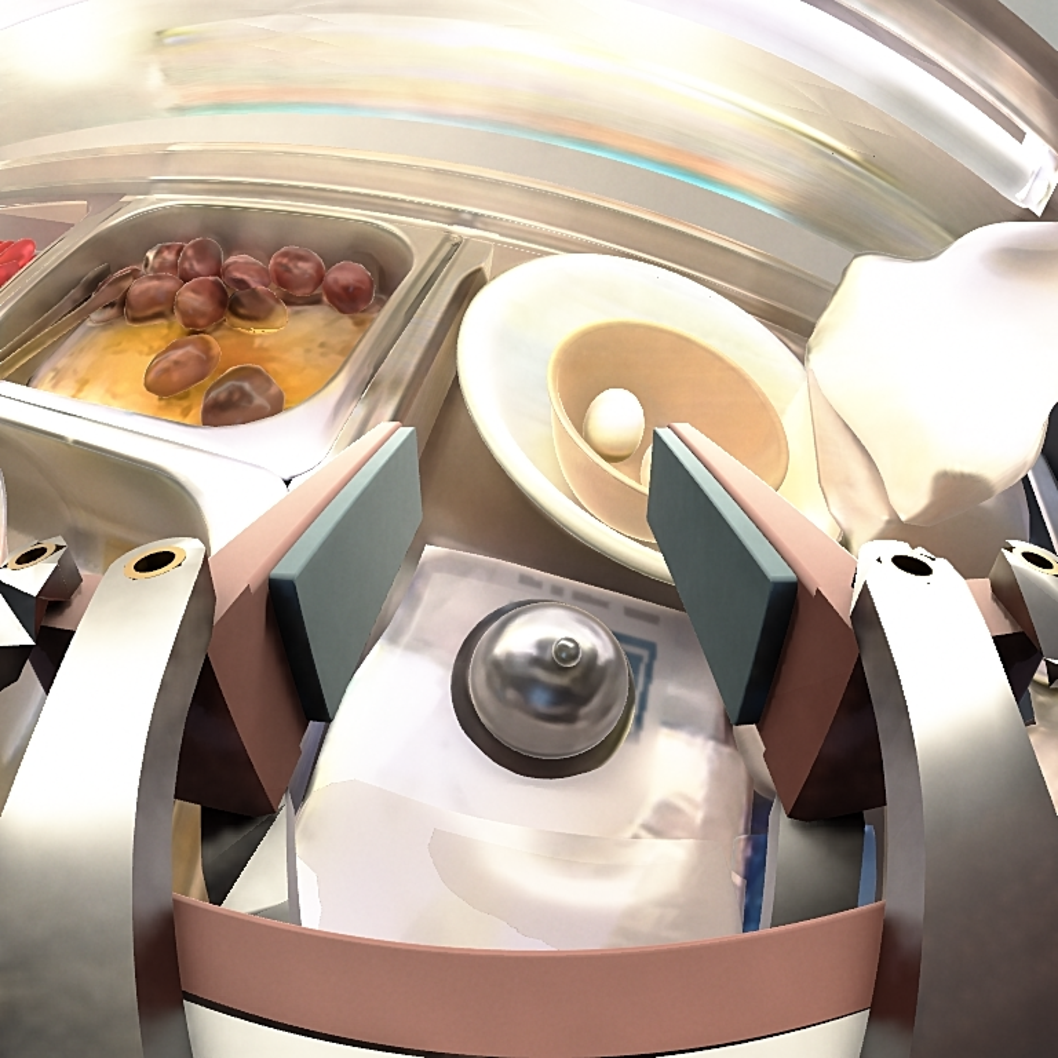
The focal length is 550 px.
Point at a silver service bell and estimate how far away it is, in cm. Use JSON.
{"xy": [509, 701], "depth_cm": 20.9}
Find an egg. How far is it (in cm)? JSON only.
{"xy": [613, 423], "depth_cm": 31.9}
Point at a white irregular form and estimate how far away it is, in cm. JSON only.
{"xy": [966, 412], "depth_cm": 18.0}
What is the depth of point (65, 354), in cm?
31.2
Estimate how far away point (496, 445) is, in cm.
24.7
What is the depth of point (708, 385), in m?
0.338
